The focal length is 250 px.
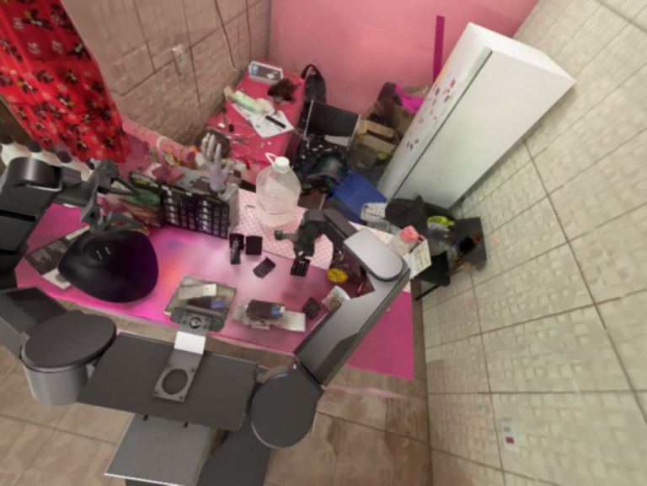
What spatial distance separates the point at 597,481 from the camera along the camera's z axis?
88.6 cm

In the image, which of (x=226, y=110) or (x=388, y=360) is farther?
(x=226, y=110)

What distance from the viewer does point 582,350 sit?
1039mm

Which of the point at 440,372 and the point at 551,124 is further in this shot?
the point at 440,372

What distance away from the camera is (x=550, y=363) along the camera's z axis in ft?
3.738

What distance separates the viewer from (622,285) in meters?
0.977

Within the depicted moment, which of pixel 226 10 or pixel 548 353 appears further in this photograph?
pixel 226 10

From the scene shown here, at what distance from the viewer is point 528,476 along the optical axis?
109.1 cm

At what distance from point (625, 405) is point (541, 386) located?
0.959 ft

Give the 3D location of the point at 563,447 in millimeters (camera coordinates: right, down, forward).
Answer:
(970, 827, 1006)

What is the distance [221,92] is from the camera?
1.820 m

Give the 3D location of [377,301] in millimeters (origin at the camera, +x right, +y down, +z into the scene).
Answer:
(122, 132, 560)

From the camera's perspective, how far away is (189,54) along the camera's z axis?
1352mm

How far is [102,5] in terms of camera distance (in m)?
0.836

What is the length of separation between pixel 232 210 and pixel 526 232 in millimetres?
1628

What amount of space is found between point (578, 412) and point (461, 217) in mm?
1434

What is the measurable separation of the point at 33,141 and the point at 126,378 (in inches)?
32.98
